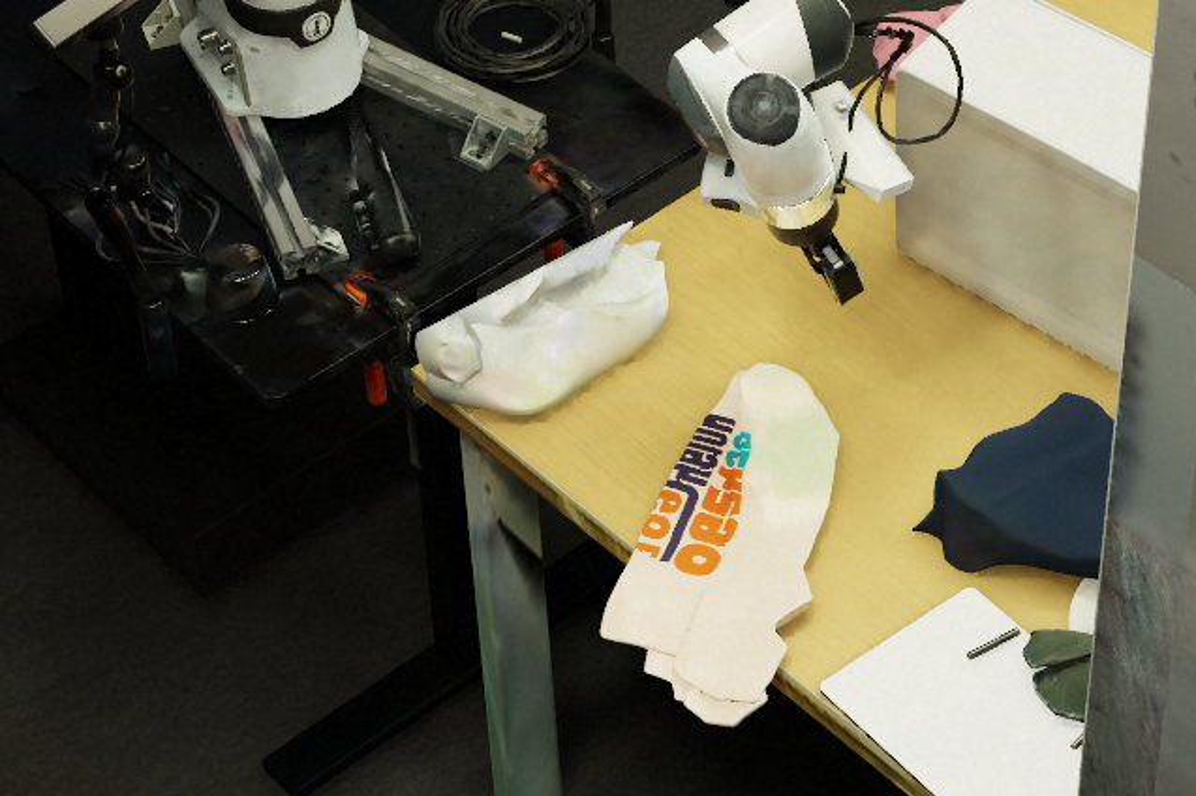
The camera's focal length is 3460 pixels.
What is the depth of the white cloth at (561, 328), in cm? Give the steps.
Actual span ≈ 28.4 cm
Edges: (435, 396), (664, 274)
Span in the image = sqrt((664 - 435)^2 + (396 - 274)^2) = 259 px
Depth = focal length * actual span / span in the image = 3460 * 28.4 / 259 = 379.4 cm
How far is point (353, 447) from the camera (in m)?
4.390
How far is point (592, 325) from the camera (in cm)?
357.7
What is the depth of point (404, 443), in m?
4.461
